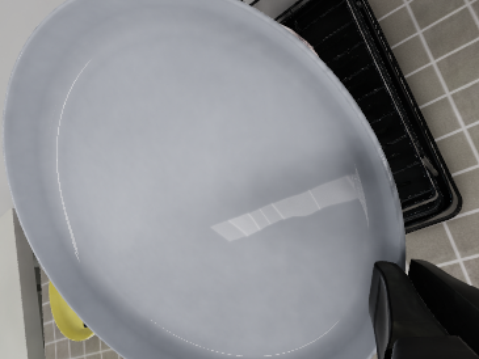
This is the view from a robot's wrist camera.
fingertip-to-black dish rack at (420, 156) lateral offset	63 millimetres to the right
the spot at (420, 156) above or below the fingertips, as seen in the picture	above
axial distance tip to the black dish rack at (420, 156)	122 millimetres
